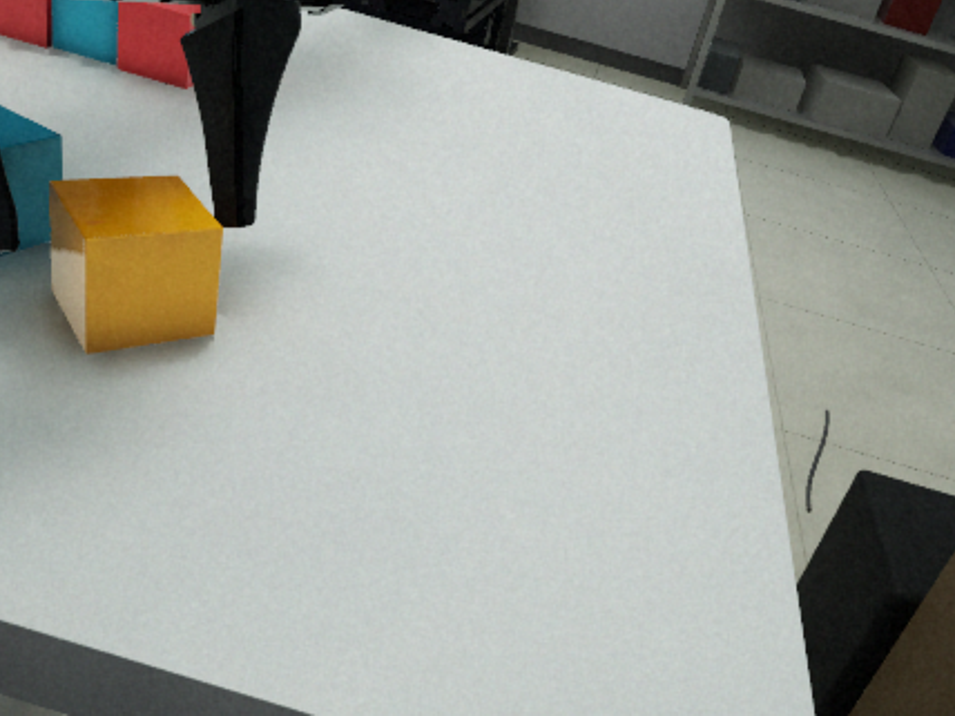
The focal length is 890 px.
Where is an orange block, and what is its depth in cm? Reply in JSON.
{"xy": [130, 239], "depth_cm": 25.6}
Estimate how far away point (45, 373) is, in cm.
25.6
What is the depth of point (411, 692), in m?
0.195
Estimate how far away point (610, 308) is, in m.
0.374
